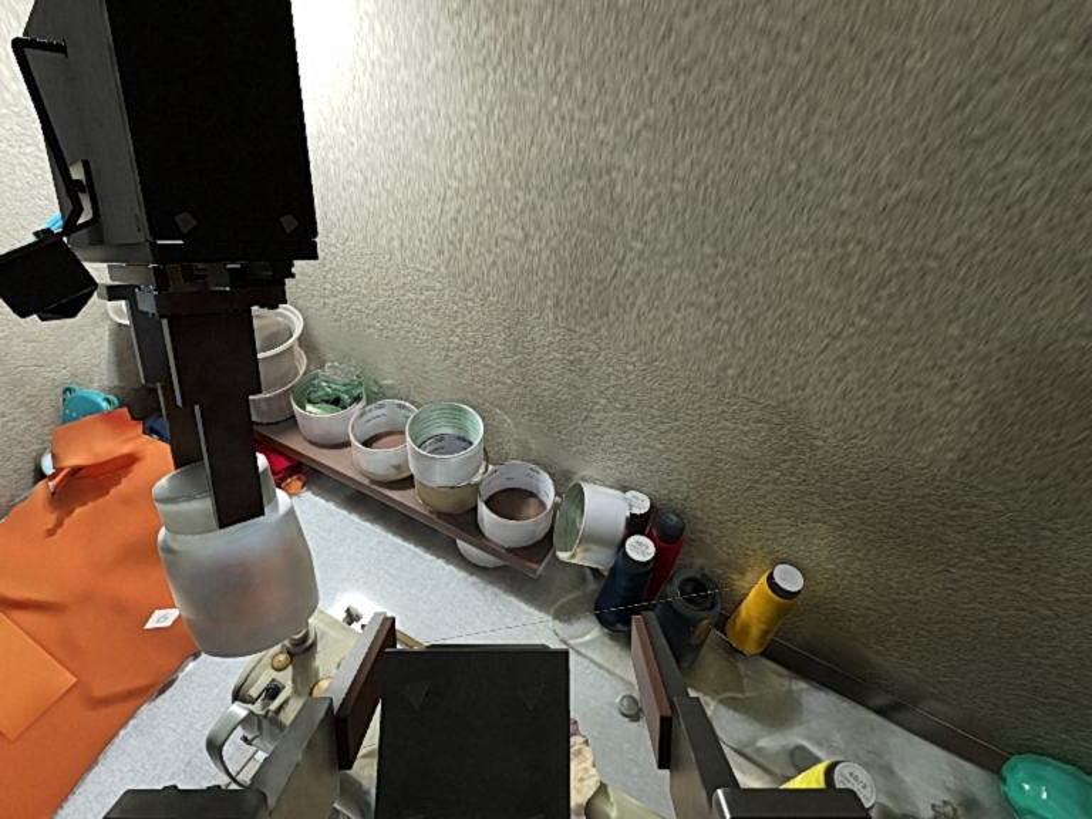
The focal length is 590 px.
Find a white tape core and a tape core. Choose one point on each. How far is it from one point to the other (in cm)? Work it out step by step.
White tape core: pixel (590, 515), depth ≈ 58.0 cm
Tape core: pixel (450, 421), depth ≈ 66.6 cm
Difference across the image ≈ 17.6 cm
Depth difference = 66.6 − 58.0 = 8.6 cm
Total distance = √(difference across the image² + depth difference²) = √(17.6² + 8.6²) = 19.6 cm
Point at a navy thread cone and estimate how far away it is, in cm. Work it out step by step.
Position in the image: (636, 553)
Edge pixels: (607, 574), (646, 592)
Apparent size = √((646 − 607)² + (592 − 574)²) = 43 px
Physical size ≈ 4.3 cm
Depth = focal length × physical size ÷ apparent size = 590 × 4.3 ÷ 43 = 59.0 cm
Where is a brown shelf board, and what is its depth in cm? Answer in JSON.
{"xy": [332, 455], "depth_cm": 69.6}
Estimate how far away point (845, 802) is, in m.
0.10
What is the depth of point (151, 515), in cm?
65.2
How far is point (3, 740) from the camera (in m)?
0.51
